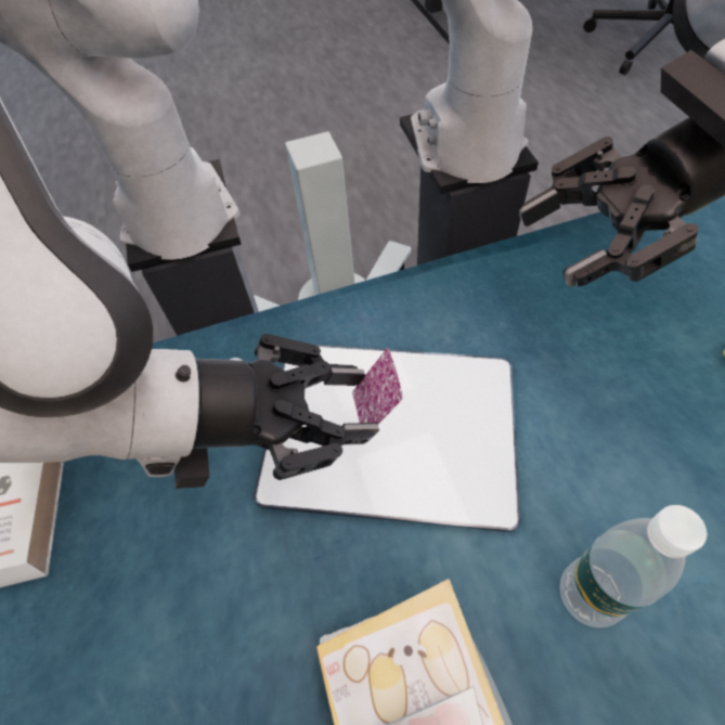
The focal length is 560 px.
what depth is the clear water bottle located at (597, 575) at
Roughly 462 mm.
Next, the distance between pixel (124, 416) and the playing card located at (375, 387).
Somewhere around 228 mm.
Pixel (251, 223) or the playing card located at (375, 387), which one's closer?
the playing card located at (375, 387)
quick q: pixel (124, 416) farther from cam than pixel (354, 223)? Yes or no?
no
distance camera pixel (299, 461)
Maybe 467 mm.
